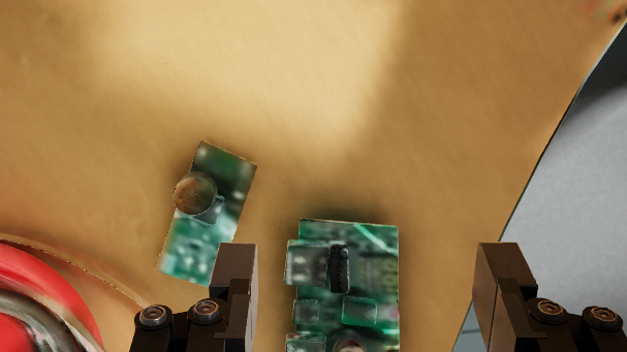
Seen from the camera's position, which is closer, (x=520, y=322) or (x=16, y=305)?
(x=520, y=322)

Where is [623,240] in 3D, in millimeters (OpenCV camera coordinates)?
(293, 61, 741)

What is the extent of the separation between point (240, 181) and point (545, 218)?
0.543 m

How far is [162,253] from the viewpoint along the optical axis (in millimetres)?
257

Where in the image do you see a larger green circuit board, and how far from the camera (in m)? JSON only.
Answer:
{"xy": [327, 331], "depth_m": 0.257}

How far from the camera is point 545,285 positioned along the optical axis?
0.754m

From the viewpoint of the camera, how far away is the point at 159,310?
14.8cm

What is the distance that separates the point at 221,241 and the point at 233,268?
9.4 cm

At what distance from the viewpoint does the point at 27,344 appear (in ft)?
0.872

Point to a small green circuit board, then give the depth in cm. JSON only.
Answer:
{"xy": [207, 181], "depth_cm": 24.3}

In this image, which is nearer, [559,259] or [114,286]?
[114,286]

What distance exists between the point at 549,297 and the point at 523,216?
90 mm

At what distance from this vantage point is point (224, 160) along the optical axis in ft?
0.813

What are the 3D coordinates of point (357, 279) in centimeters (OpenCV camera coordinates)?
(1.4, 3.3, 25.1)

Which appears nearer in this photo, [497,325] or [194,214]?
[497,325]

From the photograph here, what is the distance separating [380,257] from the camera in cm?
24.9

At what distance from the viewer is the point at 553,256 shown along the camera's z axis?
0.745 m

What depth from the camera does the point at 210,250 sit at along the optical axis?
0.841 feet
